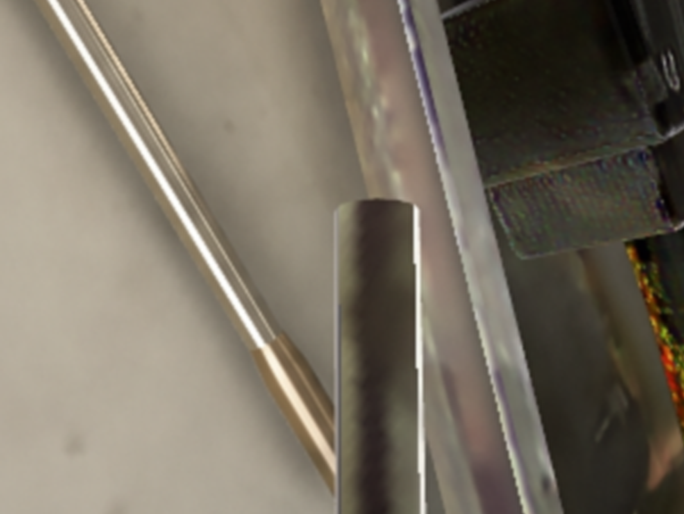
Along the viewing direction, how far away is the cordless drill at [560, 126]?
I'd estimate 261mm.
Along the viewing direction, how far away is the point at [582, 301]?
I'd estimate 348mm.
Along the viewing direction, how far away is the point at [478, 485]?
I'd estimate 258mm.
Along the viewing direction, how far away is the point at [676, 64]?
I'd estimate 254mm.
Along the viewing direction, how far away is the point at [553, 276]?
I'd estimate 338mm.
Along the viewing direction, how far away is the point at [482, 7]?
I'd estimate 266mm.
